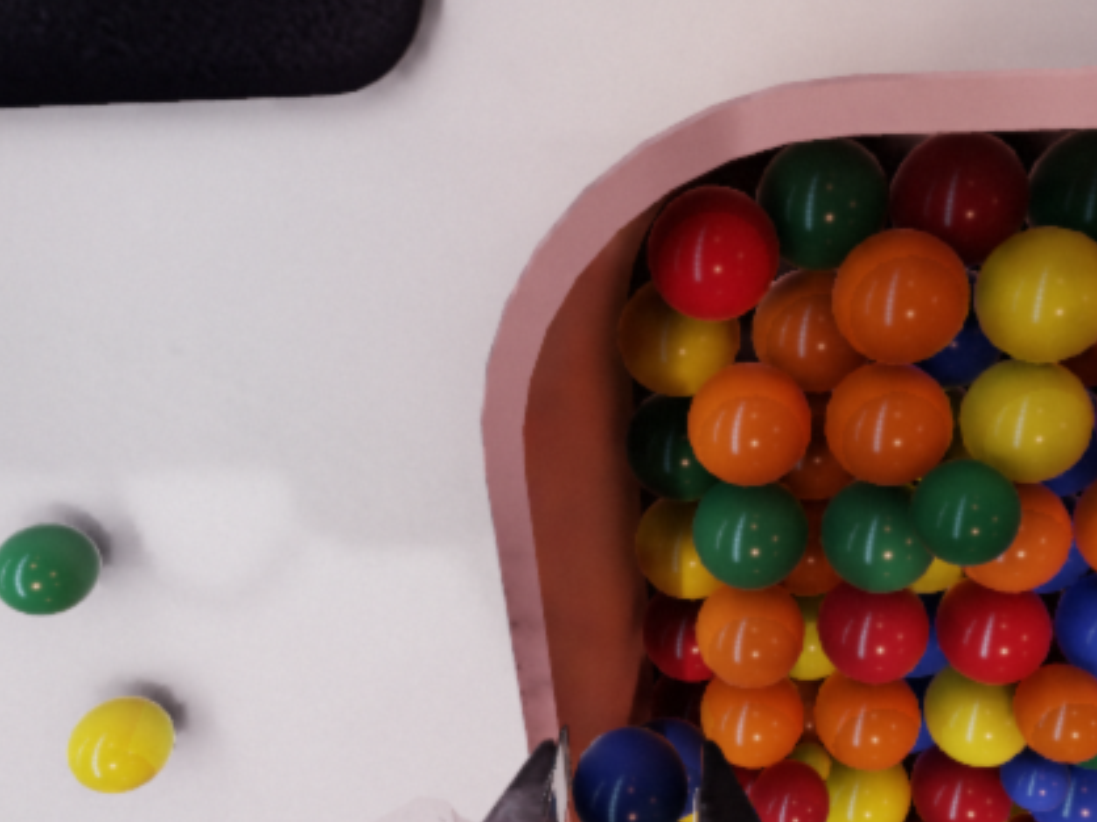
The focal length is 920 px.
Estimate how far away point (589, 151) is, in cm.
13.6
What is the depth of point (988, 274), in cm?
11.7
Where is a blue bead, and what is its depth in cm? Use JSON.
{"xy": [612, 783], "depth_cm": 9.6}
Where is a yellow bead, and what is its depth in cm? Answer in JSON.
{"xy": [1077, 287], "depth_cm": 11.0}
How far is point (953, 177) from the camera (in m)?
0.12
